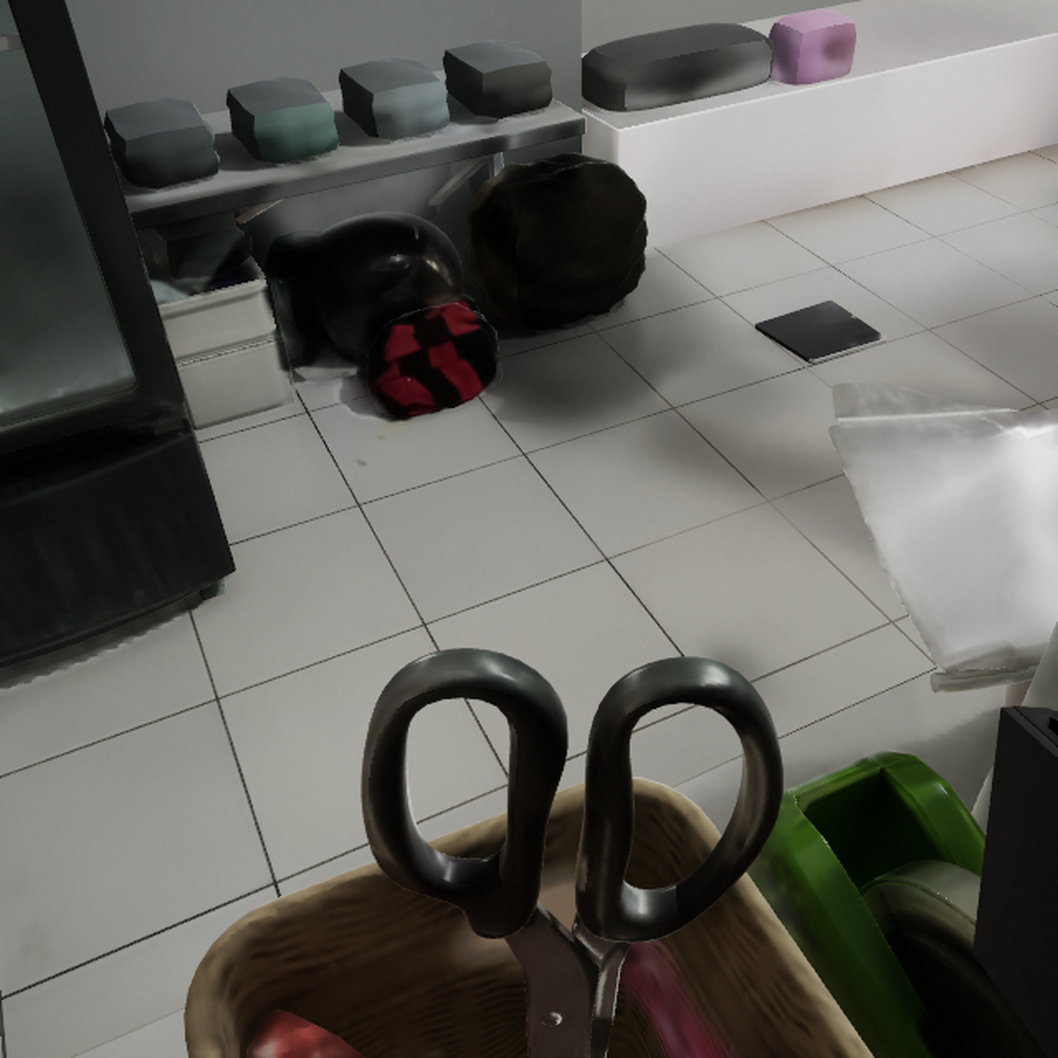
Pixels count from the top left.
Input: What's the actual width of the dark brown bag at (584, 212)?
Output: 0.37 metres
Input: Estimate the true distance between the dark brown bag at (584, 212) and the black handled scissors at (566, 994).
Output: 1.85 metres
Input: What's the actual width across the red checkered bag at (432, 376)?
Output: 0.25 metres
Input: which one is more distant the black handled scissors or the dark brown bag at (584, 212)
Output: the dark brown bag
Input: If I'm looking through this camera, how far away is the black helmet?
Output: 1.85 metres
Input: How far does the black helmet at (377, 273) sit from the red checkered bag at (432, 376)?
Output: 0.22 metres
